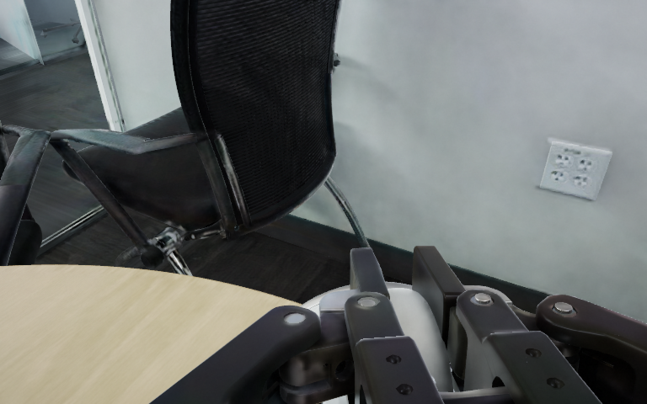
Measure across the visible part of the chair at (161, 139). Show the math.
Physical size ≈ 54.4 cm
Opposite edges: (57, 151), (333, 121)
Apparent size = √((333 - 57)² + (151 - 121)²) = 278 px
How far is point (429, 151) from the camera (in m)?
1.214
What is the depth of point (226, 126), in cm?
81.9
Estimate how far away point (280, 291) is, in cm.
143.5
